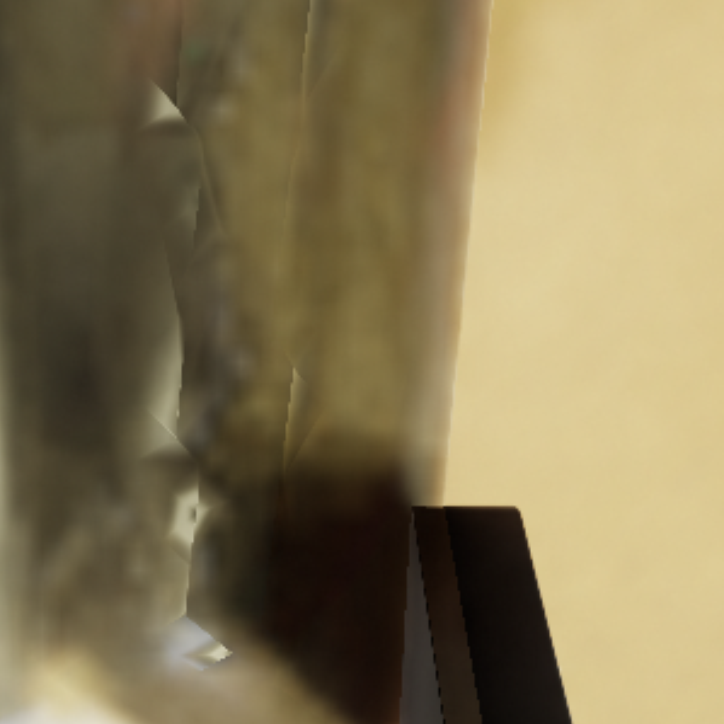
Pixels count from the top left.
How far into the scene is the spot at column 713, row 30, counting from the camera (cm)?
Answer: Approximately 16.9 cm.
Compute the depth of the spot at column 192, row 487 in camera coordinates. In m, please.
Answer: About 0.090 m.
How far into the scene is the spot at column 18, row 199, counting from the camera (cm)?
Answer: The depth is 7.9 cm.
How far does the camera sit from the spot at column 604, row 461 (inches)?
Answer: It's about 7.4 in away.
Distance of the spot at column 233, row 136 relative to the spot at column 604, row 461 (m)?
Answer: 0.117 m
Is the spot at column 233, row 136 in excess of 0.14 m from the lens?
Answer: Nope.
